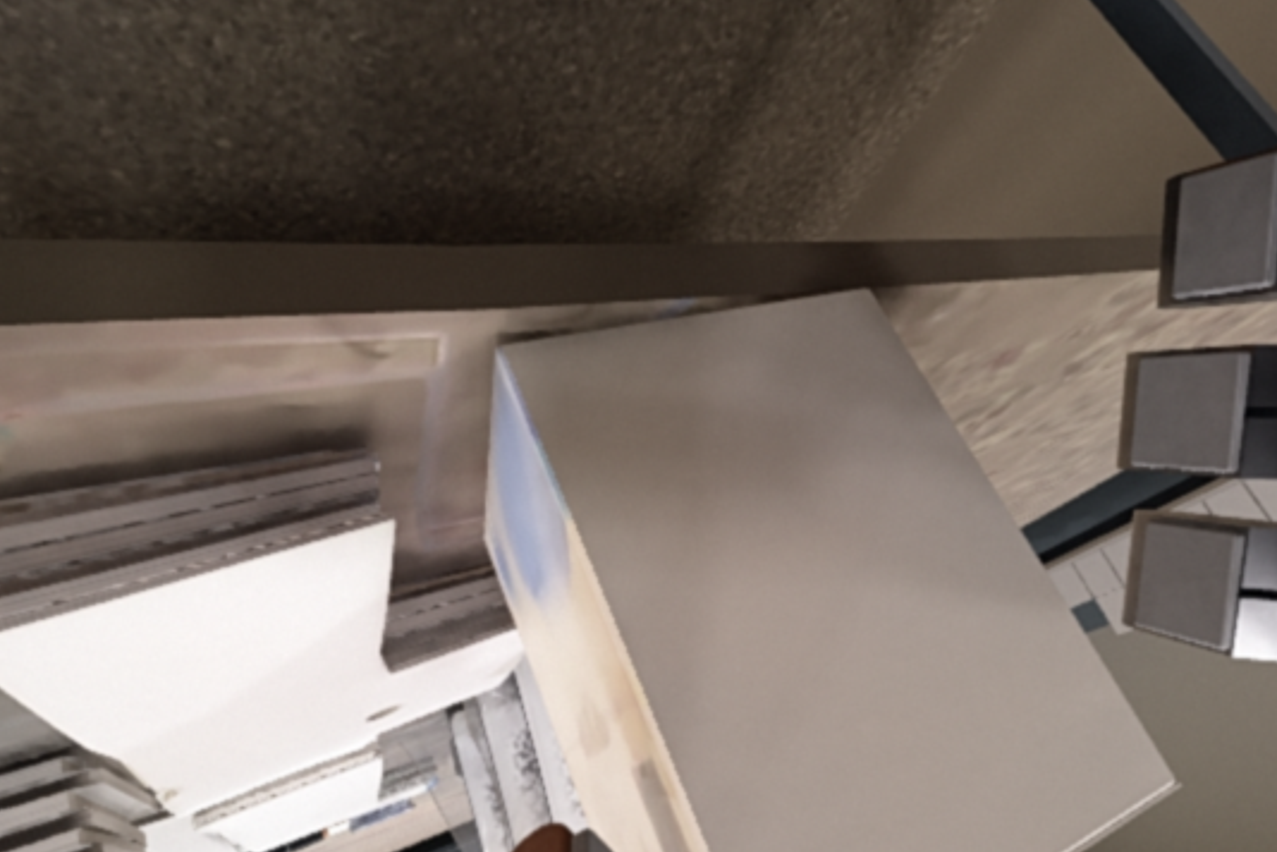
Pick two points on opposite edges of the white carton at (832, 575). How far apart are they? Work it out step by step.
Real size ≈ 14.0 cm
Opposite edges: (559, 748), (988, 478)
Size in pixels = √((988 - 559)² + (748 - 478)²) = 507 px
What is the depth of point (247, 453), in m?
0.173
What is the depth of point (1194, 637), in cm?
16.8
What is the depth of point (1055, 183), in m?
1.637
